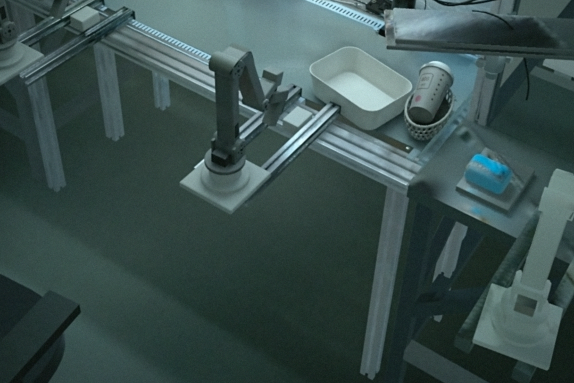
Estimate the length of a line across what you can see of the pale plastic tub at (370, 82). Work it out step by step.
Real size: about 23.1 cm
Edge pixels: (318, 60), (399, 113)
Size in the image = sqrt((399 - 318)^2 + (113 - 60)^2) = 97 px
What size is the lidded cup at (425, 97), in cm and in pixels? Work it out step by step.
Real size: about 14.4 cm
Edge pixels: (415, 119), (443, 63)
Size in the image = sqrt((443 - 415)^2 + (119 - 63)^2) = 63 px
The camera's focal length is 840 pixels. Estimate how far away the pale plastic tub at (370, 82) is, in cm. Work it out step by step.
Distance from the camera = focal length * real size / size in the image = 840 * 23.1 / 97 = 200.0 cm
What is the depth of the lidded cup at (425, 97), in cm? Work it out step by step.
Distance from the camera = focal length * real size / size in the image = 840 * 14.4 / 63 = 192.0 cm
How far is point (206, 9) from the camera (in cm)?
224.8
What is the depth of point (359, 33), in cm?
220.9
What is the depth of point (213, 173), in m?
1.664
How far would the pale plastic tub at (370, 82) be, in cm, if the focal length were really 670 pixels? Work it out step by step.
Distance from the camera = focal length * real size / size in the image = 670 * 23.1 / 97 = 159.6 cm
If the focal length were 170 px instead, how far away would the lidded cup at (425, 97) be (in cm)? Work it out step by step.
Distance from the camera = focal length * real size / size in the image = 170 * 14.4 / 63 = 38.9 cm
